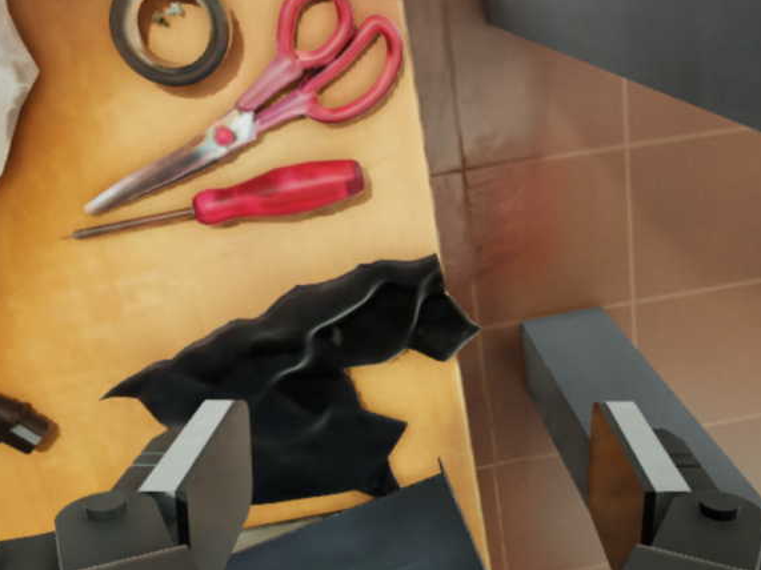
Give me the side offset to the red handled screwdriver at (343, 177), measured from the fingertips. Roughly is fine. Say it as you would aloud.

Left: two inches

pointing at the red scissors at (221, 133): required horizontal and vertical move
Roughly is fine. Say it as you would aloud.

Left: five inches and up: one inch

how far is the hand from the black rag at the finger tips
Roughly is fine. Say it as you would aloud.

Fifteen inches

